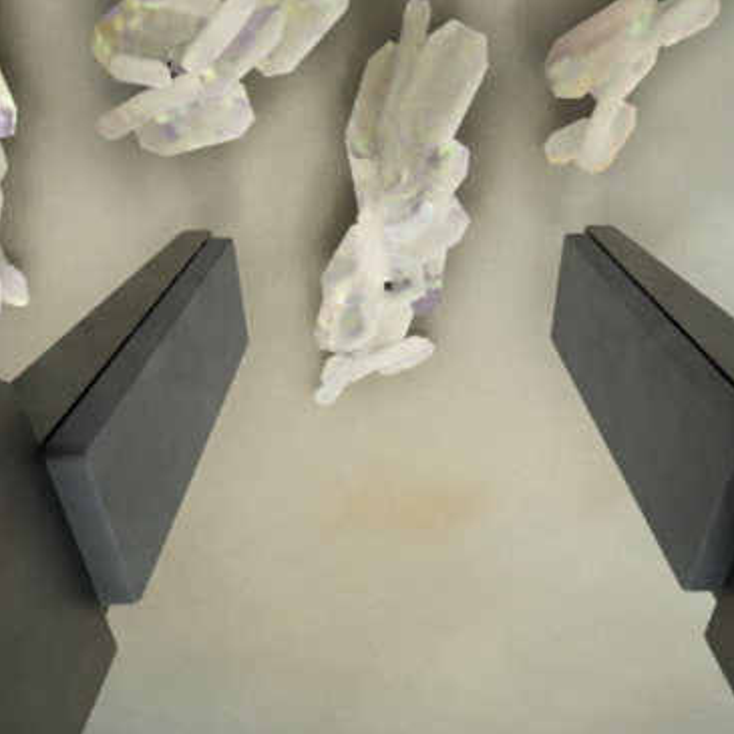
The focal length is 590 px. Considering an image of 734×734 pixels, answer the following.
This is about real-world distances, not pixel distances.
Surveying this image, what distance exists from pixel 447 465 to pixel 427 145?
7.0 cm

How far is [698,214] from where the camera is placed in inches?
3.83

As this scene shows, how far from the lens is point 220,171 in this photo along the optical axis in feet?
0.317

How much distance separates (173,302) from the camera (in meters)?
0.065

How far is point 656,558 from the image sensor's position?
0.141 m

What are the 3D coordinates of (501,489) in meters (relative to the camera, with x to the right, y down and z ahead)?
(0.031, 0.027, 0.131)

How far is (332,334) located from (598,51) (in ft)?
0.201

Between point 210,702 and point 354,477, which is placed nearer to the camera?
point 354,477

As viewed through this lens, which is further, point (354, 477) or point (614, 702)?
point (614, 702)

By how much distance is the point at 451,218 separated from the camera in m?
0.093

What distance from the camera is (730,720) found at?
0.178m

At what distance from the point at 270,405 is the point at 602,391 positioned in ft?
0.231

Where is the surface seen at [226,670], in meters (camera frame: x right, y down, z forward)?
(-0.039, 0.084, 0.167)

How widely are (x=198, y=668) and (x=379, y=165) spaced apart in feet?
0.480

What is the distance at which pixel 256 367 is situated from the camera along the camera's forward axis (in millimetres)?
116

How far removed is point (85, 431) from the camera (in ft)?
0.149

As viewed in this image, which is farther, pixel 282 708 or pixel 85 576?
pixel 282 708

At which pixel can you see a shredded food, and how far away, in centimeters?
[411,214], 9.0 centimeters
